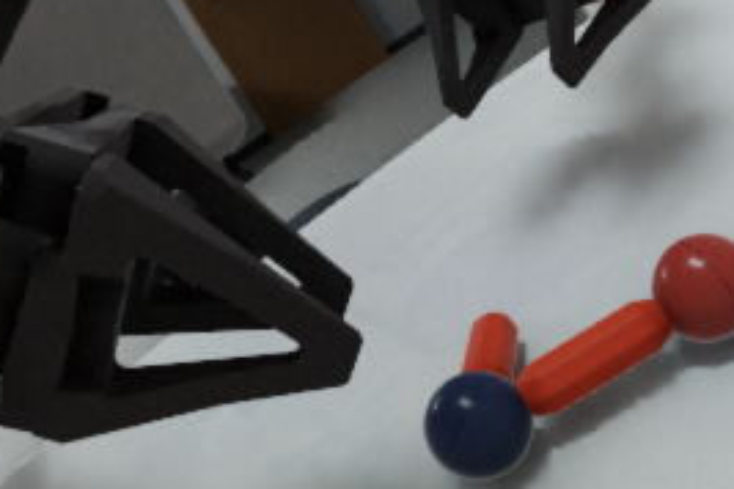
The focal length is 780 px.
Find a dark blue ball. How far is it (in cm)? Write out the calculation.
Pixel: (476, 427)
Edge pixels: (478, 370), (478, 480)
Apparent size = 480 - 370 = 110 px
Real size ≈ 3.3 cm
Depth = focal length × real size / apparent size = 780 × 3.3 / 110 = 23.4 cm
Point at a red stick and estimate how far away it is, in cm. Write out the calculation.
Pixel: (575, 355)
Edge pixels: (523, 400), (664, 314)
Apparent size = √((664 - 523)² + (400 - 314)²) = 165 px
Real size ≈ 5.1 cm
Depth = focal length × real size / apparent size = 780 × 5.1 / 165 = 24.1 cm
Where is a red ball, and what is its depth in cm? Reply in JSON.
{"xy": [696, 292], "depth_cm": 22.7}
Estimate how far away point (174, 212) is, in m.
0.161
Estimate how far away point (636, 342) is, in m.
0.235
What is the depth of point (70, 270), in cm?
14.8
